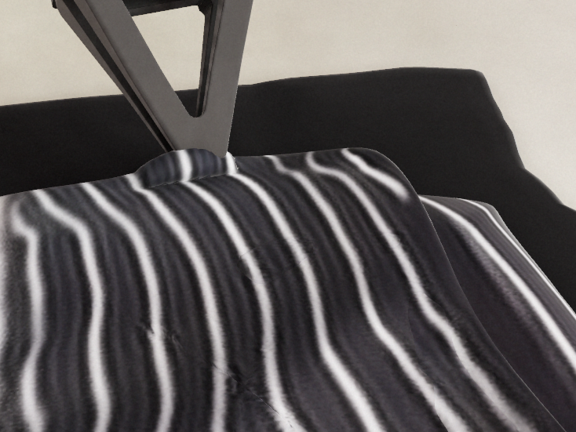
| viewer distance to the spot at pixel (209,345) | 0.27 m |
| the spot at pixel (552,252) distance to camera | 0.36 m |
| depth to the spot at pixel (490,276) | 0.30 m |
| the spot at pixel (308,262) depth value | 0.31 m |
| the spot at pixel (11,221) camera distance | 0.32 m |
